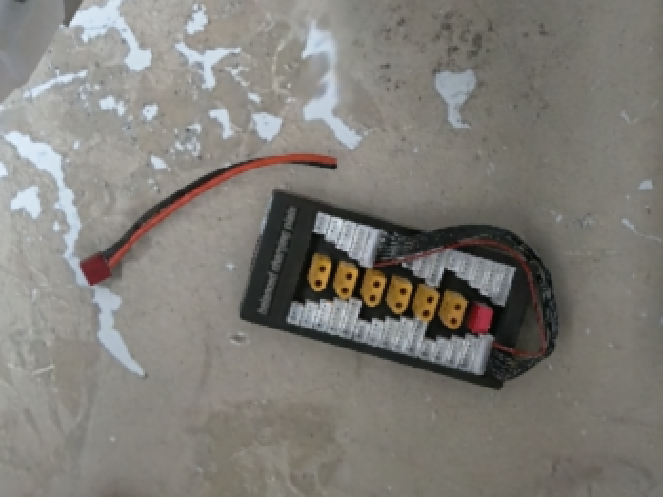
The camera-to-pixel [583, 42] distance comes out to 517 mm.
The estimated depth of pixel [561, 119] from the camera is 523 mm.
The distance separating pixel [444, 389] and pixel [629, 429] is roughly 100 mm.
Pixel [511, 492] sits 553 mm from the camera.
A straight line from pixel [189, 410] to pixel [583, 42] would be 276 mm long.
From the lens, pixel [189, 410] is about 528 mm away.
